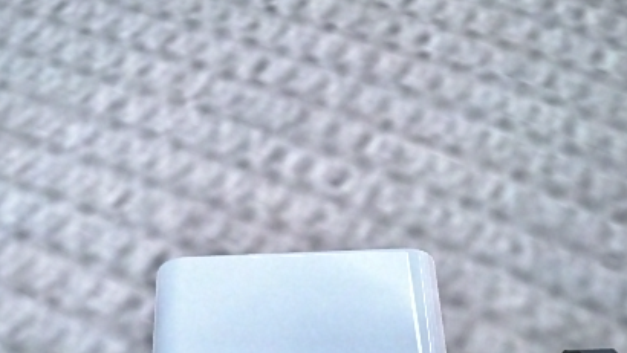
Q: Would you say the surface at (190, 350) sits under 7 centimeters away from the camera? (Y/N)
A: N
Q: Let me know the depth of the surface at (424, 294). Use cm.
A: approximately 16.6 centimeters
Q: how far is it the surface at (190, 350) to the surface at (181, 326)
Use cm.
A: approximately 0.5 centimeters
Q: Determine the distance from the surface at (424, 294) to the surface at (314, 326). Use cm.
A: approximately 1.9 centimeters
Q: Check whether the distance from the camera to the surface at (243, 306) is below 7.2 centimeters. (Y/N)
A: N
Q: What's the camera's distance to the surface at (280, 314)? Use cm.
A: approximately 16.3 centimeters
